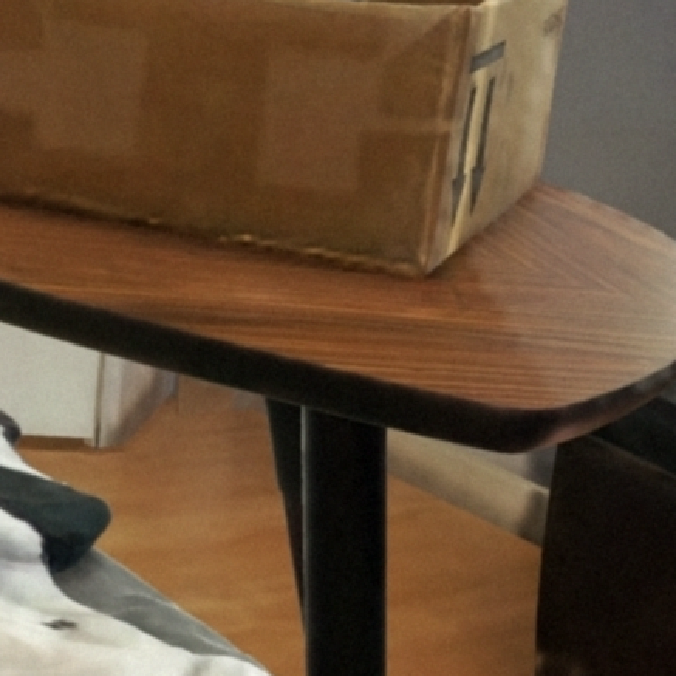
In the actual world, the brown box at (237,75) is how far from point (478,430)?
A: 0.215 m B: 0.443 m
Answer: A
Distance of point (672,251) from camera < 0.8 m?
A: Yes B: No
Answer: B
Depth comparison between point (447,246) and point (33,599): which is farther?
A: point (33,599) B: point (447,246)
Answer: A
Find the distance between point (478,430) and the camera.
A: 0.175 m B: 0.381 m C: 0.831 m
Answer: C
What's the camera depth reading for the brown box at (237,75)?
A: 0.974 m B: 0.501 m
Answer: A
